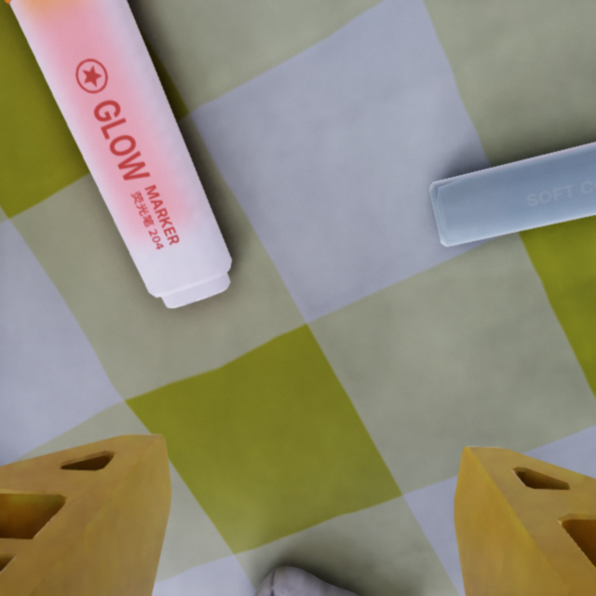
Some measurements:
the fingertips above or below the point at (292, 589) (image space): above
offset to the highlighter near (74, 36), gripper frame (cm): 5 to the left; 5 up; 8 forward
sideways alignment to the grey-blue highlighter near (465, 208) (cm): 3 to the right
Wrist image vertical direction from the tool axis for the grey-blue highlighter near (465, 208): up
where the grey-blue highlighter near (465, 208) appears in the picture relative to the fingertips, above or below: above
